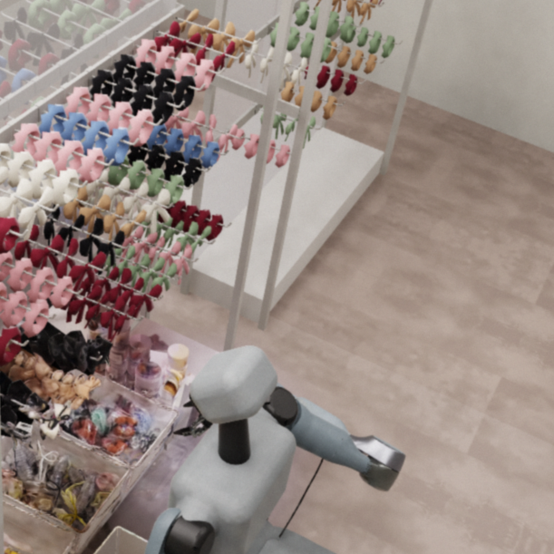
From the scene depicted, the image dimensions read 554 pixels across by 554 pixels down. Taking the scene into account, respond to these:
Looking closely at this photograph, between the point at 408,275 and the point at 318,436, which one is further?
the point at 408,275

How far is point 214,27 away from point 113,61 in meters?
0.342

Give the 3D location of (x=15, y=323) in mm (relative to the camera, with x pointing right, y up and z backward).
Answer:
(-578, -102, -2318)

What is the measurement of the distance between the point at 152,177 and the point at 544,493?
5.611 ft

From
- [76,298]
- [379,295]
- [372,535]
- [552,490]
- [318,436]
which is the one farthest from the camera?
[379,295]

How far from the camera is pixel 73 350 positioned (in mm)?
2612

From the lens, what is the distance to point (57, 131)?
2381 millimetres

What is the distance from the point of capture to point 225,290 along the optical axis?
3800 mm

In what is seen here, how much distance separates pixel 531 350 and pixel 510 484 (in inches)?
26.80

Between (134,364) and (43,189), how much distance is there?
106.0cm

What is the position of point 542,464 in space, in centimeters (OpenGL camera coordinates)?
(90.2, -63.7, -351.0)

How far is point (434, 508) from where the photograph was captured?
10.845 feet

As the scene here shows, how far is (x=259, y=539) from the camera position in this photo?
253.9cm

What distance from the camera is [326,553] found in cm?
281.8

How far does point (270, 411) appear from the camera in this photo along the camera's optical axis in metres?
2.471

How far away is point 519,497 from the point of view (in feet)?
11.120

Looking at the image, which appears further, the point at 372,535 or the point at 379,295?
the point at 379,295

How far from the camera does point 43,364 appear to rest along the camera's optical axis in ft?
8.504

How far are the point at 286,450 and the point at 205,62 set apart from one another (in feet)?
3.163

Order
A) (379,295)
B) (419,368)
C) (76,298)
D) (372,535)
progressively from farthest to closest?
(379,295) → (419,368) → (372,535) → (76,298)

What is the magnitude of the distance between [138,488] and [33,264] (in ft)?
3.400

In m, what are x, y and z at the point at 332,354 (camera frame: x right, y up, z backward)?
(0.200, -0.282, -3.752)

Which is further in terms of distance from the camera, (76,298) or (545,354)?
(545,354)
